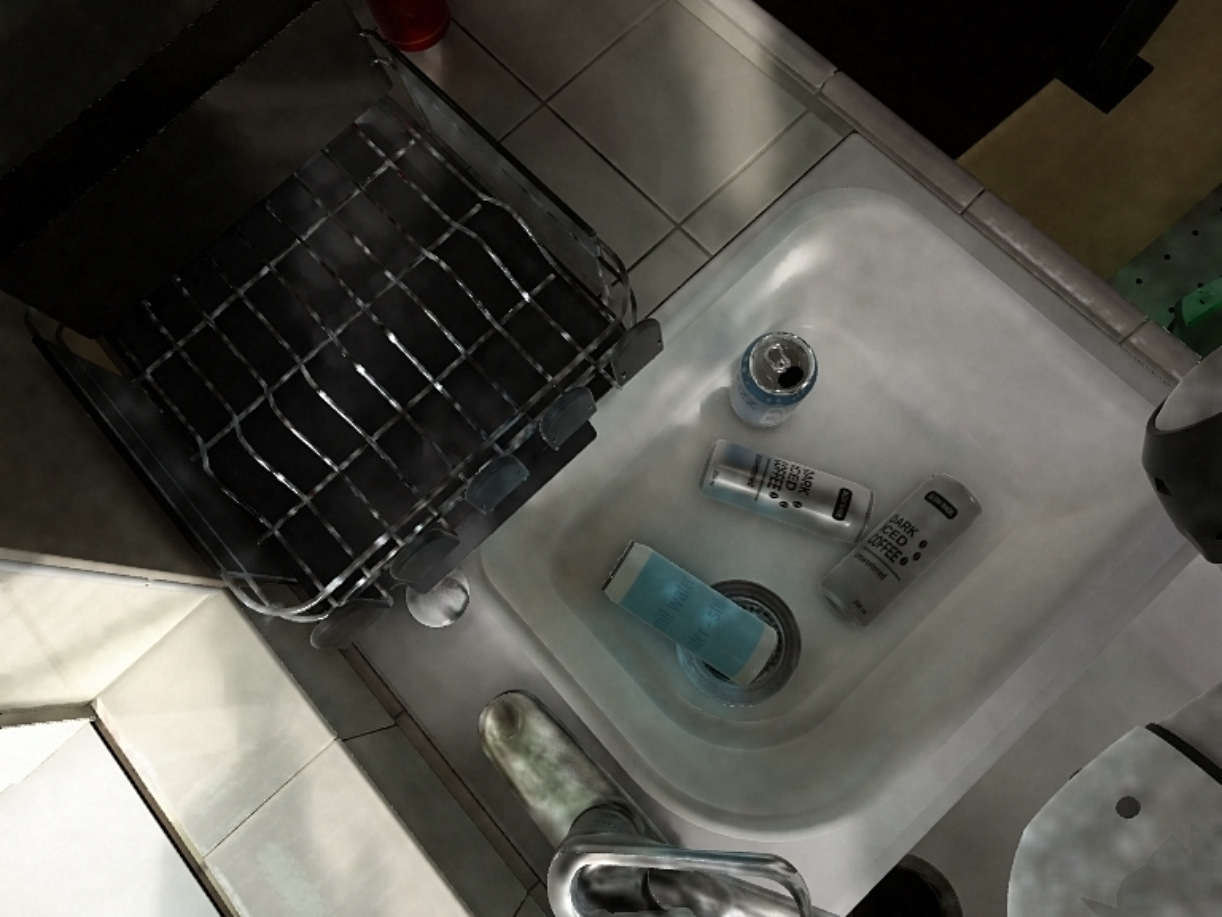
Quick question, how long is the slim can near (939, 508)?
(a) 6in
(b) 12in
a
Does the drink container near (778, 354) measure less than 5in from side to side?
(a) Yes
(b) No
a
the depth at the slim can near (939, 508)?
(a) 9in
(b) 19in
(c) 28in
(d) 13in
c
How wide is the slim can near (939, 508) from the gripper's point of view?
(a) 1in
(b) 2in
b
